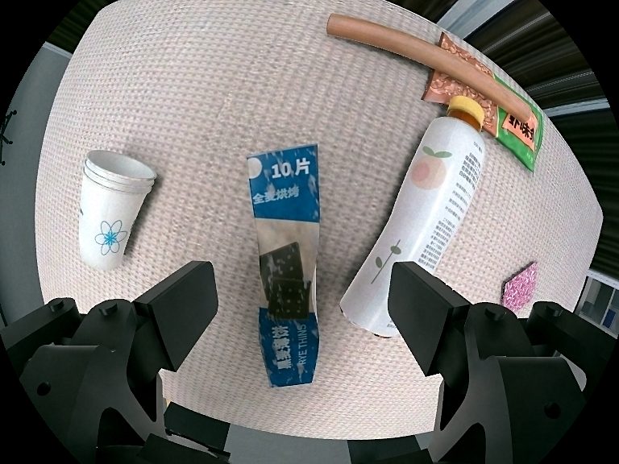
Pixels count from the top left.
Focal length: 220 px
Prompt: What depth would a depth sensor at the camera report for the white paper cups at 111,180?
1. 124 millimeters
2. 57 millimeters
Response: 1. 124 millimeters

Prompt: Tell me how far into the scene the white bottle at 443,185 sits, measured from the camera.
1. 285 millimeters
2. 596 millimeters
3. 136 millimeters
4. 65 millimeters
Response: 3. 136 millimeters

Prompt: Checking: how far is the blue food package at 280,277 from my camera right now?
1. 1156 millimeters
2. 299 millimeters
3. 588 millimeters
4. 152 millimeters
Response: 4. 152 millimeters

Prompt: I'd like the distance from the camera to the pink playing cards at 527,285.
1. 303 millimeters
2. 431 millimeters
3. 214 millimeters
4. 611 millimeters
Response: 3. 214 millimeters

Prompt: checking depth order, the spot at pixel 405,245 or the spot at pixel 180,140 nearer the camera?
1. the spot at pixel 405,245
2. the spot at pixel 180,140
Response: 1. the spot at pixel 405,245

Prompt: does the spot at pixel 184,83 sit further than 300 millimeters away from the lens
1. No
2. Yes
Response: 1. No

Prompt: Which is at a greater distance from the camera, the spot at pixel 446,31 or the spot at pixel 187,376?
1. the spot at pixel 446,31
2. the spot at pixel 187,376
Response: 2. the spot at pixel 187,376

